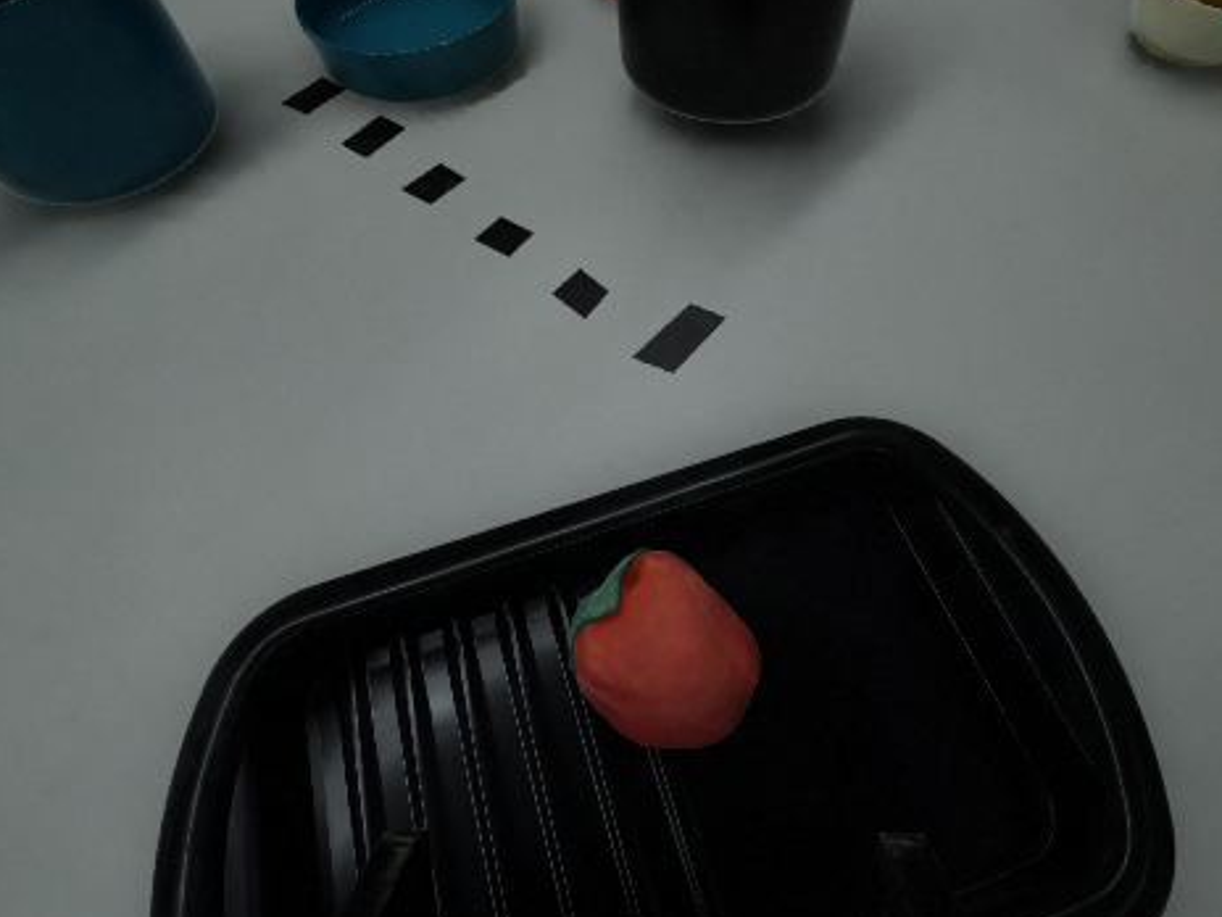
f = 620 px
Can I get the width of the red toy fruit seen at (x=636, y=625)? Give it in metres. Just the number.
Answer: 0.053
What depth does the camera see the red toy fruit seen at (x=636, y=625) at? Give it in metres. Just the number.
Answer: 0.156
